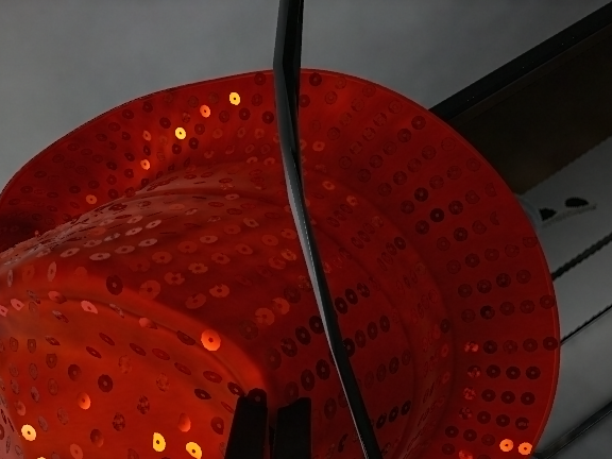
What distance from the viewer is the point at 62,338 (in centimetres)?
13.5

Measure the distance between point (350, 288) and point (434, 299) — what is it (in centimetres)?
4.0

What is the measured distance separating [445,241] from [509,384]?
0.181 feet

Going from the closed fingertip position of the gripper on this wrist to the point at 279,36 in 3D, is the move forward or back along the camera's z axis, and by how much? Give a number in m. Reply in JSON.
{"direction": "back", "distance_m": 0.067}

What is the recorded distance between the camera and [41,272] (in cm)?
12.4

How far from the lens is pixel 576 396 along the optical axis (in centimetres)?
71.9

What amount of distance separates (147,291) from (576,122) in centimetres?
29.9

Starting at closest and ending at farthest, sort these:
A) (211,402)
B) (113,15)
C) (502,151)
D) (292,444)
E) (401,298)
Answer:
(292,444)
(211,402)
(401,298)
(502,151)
(113,15)

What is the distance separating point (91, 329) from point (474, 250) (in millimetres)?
120

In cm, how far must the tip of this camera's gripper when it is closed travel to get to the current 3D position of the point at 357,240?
6.3

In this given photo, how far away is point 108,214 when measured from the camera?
0.541 ft

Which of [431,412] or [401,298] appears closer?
[401,298]

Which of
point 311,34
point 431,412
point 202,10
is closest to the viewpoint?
point 431,412

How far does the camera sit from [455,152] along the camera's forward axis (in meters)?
0.167

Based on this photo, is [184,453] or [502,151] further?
[502,151]

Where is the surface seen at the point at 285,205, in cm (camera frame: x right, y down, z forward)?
(-0.7, -0.8, 15.6)

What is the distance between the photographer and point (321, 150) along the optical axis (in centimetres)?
17.9

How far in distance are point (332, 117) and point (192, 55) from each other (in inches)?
8.79

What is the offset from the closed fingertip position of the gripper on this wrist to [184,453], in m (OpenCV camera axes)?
(-0.025, 0.010, 0.013)

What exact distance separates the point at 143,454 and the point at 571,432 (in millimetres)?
725

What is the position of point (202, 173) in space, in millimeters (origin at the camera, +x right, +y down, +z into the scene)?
(-41, -22, 195)

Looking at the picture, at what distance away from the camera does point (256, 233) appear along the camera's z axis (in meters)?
0.139

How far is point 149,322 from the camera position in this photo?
0.115 m

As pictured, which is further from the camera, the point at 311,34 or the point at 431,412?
the point at 311,34

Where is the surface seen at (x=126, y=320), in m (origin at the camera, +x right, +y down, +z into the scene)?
(-0.043, 0.022, 0.118)

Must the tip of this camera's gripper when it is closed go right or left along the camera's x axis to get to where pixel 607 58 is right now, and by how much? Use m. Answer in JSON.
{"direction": "right", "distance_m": 0.178}

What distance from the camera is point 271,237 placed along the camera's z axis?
13.8cm
